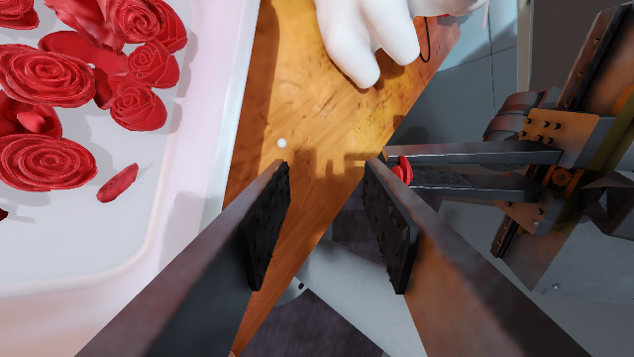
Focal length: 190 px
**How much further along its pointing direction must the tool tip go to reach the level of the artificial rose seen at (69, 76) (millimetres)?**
24 millimeters ahead.

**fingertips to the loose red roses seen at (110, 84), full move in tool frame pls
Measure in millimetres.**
Approximately 144 millimeters left, 47 millimeters up and 47 millimeters forward.

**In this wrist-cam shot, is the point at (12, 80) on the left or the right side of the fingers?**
Easy: left.

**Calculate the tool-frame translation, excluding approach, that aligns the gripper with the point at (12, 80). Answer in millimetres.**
The in-plane displacement from the gripper axis to the point at (12, 80) amounts to 151 millimeters left and 46 millimeters up.

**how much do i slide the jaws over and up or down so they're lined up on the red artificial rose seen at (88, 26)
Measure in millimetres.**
Shift 134 millimeters left and 76 millimeters up.

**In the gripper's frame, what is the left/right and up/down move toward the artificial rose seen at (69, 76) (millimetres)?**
Roughly 141 millimeters left and 49 millimeters up.

